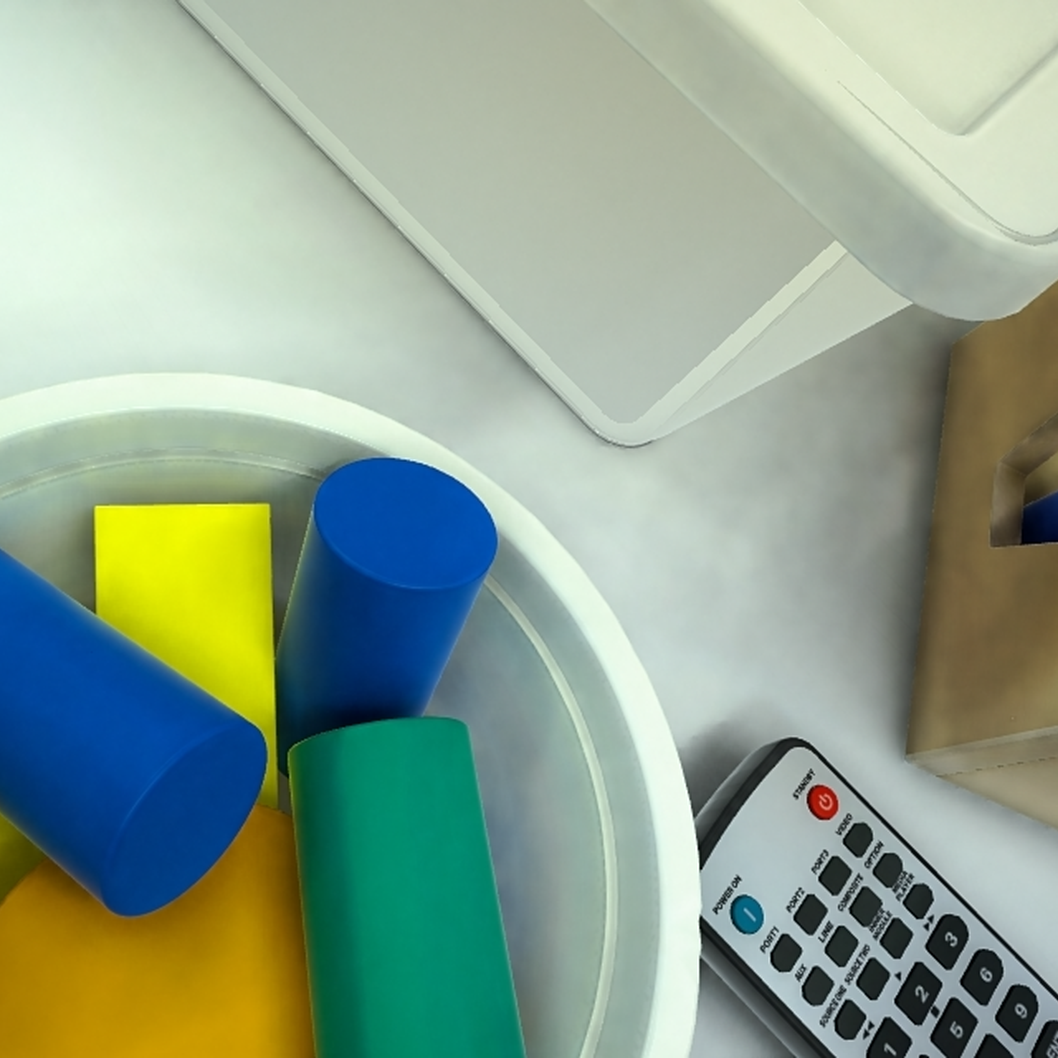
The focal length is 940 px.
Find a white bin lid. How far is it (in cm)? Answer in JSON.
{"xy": [1019, 129], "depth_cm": 13.9}
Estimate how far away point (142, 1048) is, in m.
0.132
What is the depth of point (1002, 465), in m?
0.251
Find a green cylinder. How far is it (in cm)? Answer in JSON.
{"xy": [354, 799], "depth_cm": 13.8}
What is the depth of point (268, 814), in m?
0.155
